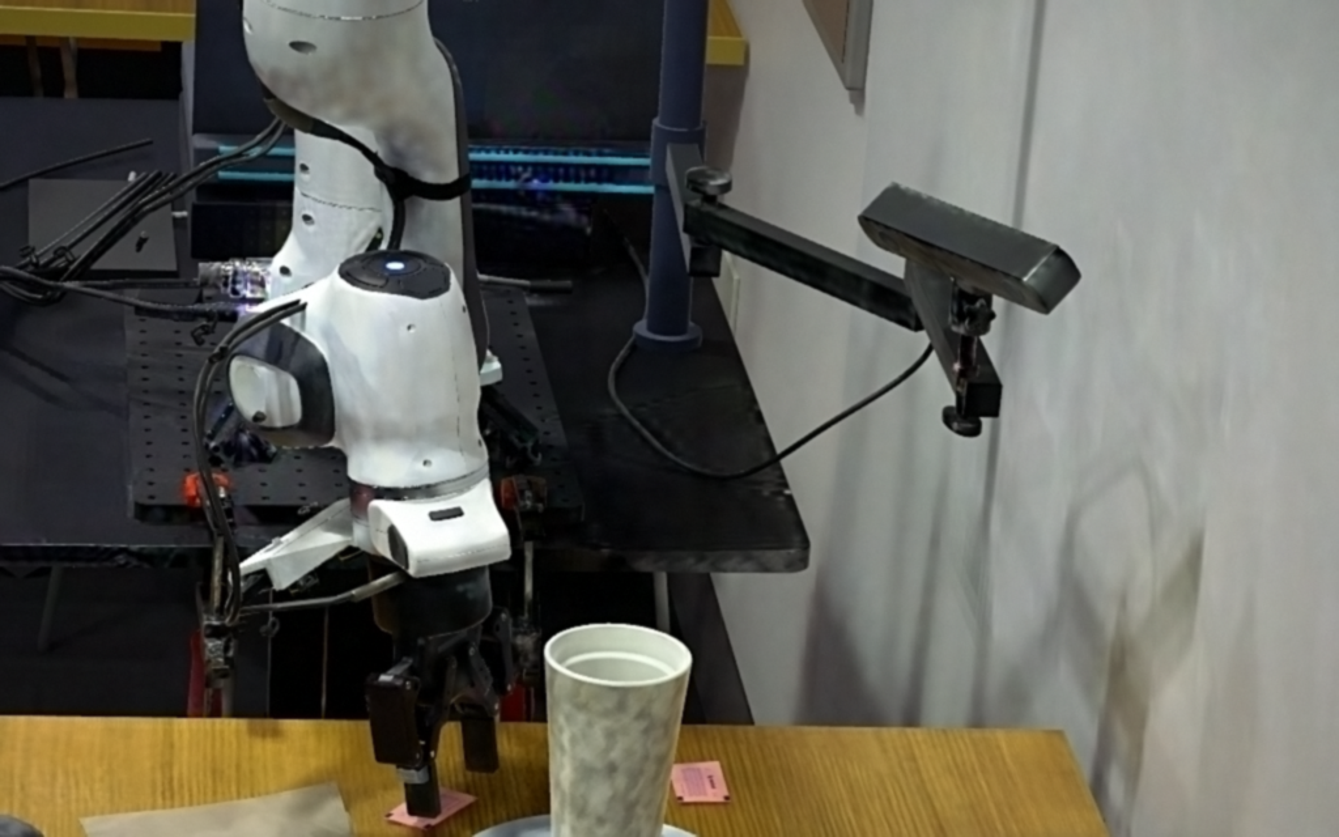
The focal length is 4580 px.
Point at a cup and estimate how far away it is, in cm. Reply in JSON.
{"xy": [628, 683], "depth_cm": 273.0}
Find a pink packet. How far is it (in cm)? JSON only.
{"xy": [702, 785], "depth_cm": 296.2}
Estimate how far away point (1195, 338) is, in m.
2.86
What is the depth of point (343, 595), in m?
2.78
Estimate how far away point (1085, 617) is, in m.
3.14
